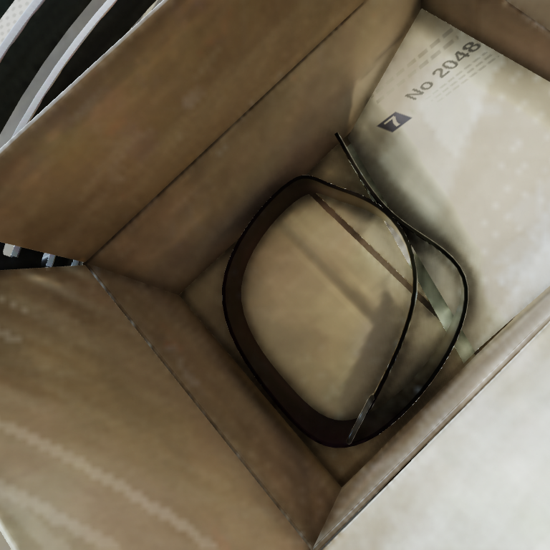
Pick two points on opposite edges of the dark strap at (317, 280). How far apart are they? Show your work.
Real size ≈ 19.7 cm
Endpoints: (256, 213), (422, 394)
Size in pixels = √((422 - 256)² + (394 - 213)²) = 246 px
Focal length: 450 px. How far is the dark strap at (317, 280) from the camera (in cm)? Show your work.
Depth = focal length × real size / size in pixels = 450 × 19.7 / 246 = 36.0 cm
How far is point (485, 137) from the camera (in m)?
0.33
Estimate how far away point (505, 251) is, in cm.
32.9
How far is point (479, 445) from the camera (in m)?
0.23
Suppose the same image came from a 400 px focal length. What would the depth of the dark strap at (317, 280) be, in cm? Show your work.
Depth = focal length × real size / size in pixels = 400 × 19.7 / 246 = 32.0 cm
